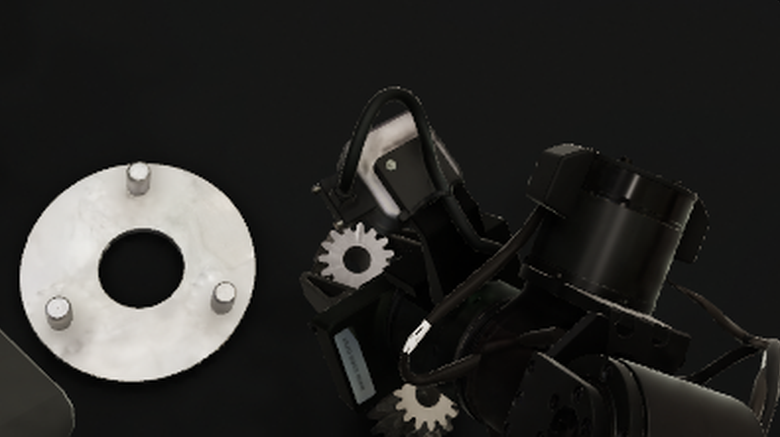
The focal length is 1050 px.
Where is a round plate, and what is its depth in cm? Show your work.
Location: (93, 201)
Edges: (55, 356), (220, 191)
Size in pixels = sqrt((220 - 55)**2 + (356 - 191)**2) = 233 px
Actual size ~ 13.6 cm
Distance from the camera = focal length * actual size / size in pixels = 1050 * 13.6 / 233 = 61.3 cm
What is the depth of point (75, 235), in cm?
64.1
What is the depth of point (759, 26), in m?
0.890
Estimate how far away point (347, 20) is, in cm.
77.2
